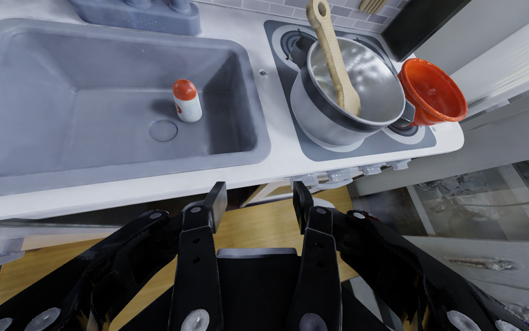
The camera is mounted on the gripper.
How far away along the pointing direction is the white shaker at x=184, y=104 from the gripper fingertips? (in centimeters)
10.7
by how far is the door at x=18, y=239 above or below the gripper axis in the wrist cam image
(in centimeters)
8.7 down
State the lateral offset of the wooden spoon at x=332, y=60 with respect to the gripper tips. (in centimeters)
8.1 to the right
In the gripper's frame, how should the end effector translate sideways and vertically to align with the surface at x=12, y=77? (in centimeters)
23.7 to the left and 9.4 up
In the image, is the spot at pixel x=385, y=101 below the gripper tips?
no
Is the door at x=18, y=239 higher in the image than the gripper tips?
no
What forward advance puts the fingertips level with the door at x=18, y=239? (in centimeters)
4.2
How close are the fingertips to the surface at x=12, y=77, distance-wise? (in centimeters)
26.0
